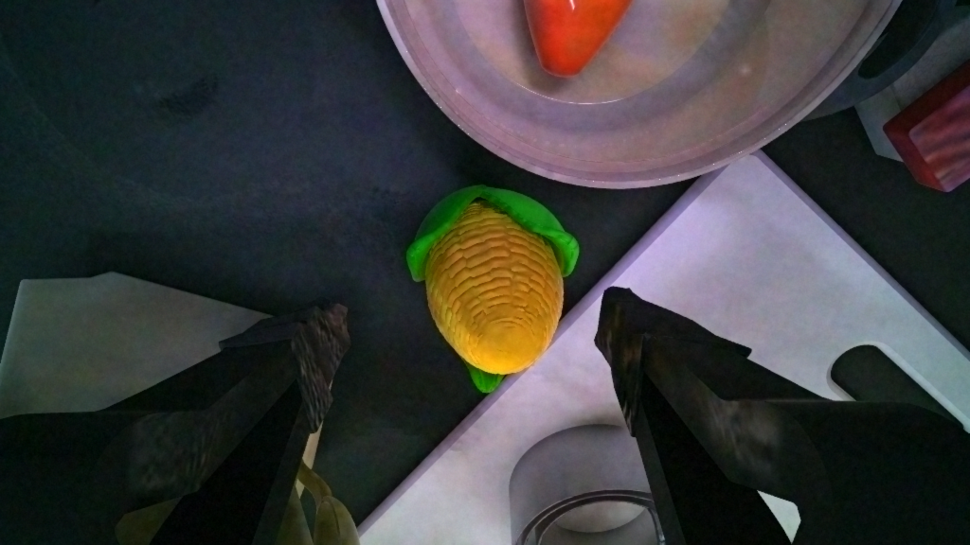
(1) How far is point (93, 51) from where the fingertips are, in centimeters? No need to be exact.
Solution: 15 cm
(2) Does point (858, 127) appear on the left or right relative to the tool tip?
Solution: right
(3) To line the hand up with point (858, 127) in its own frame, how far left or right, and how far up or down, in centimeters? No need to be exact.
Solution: 13 cm to the right, then 4 cm up
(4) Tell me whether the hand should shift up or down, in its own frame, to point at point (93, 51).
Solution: up
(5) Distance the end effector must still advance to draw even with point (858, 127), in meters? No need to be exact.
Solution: 0.06 m
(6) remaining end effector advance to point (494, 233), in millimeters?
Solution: 12 mm
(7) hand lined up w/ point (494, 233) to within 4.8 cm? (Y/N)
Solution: Y
